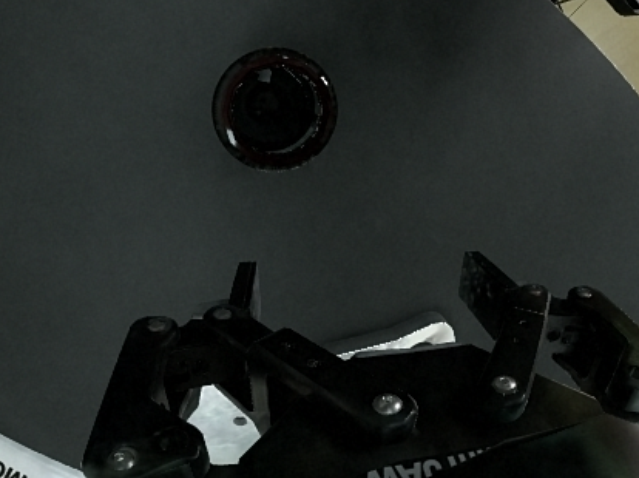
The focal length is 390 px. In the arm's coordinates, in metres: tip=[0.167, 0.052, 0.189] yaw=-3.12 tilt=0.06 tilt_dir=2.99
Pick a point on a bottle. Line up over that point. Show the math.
Bottle: pixel (267, 128)
Where the gripper would land: (313, 191)
Gap right in the picture ≈ -0.032 m
Gap up in the picture ≈ 0.049 m
Picture right, in the arm's axes = (cos(yaw), sin(yaw)) = (cos(-3.12), sin(-3.12)) = (-1.000, -0.022)
Picture up, in the arm's axes = (-sin(yaw), cos(yaw)) = (0.022, -1.000)
Move = gap right × picture right + gap up × picture up = -0.032 × (-1.000, -0.022) + 0.049 × (0.022, -1.000) = (0.033, -0.048) m
New position = tip + move = (0.167, 0.052) + (0.033, -0.048) = (0.200, 0.004) m
Length of the move = √(0.033² + (-0.048)²) = 0.058 m
Already lined up (within 0.02 m)? 0.058 ≥ 0.02, so no
